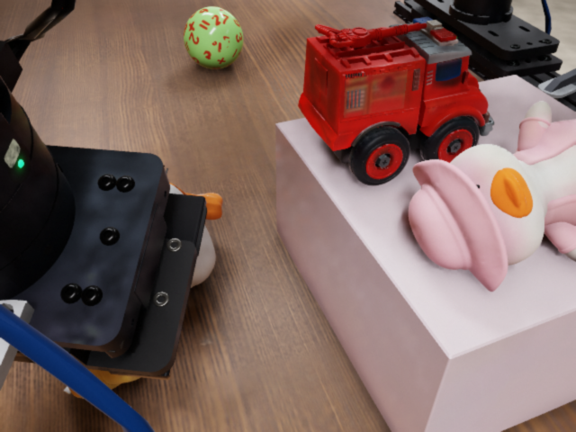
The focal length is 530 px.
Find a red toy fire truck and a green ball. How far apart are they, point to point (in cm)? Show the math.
Red toy fire truck: at (361, 88), depth: about 24.8 cm
Green ball: at (205, 44), depth: about 55.9 cm
Gap across the image: about 17.3 cm
Depth gap = 55.9 - 24.8 = 31.1 cm
Total distance = sqrt(gap across the image^2 + depth gap^2) = sqrt(17.3^2 + 31.1^2) = 35.6 cm
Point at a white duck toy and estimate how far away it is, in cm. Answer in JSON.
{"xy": [503, 196], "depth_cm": 20.7}
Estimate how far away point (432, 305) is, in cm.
22.0
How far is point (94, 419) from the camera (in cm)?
28.0
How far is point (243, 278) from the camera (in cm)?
35.7
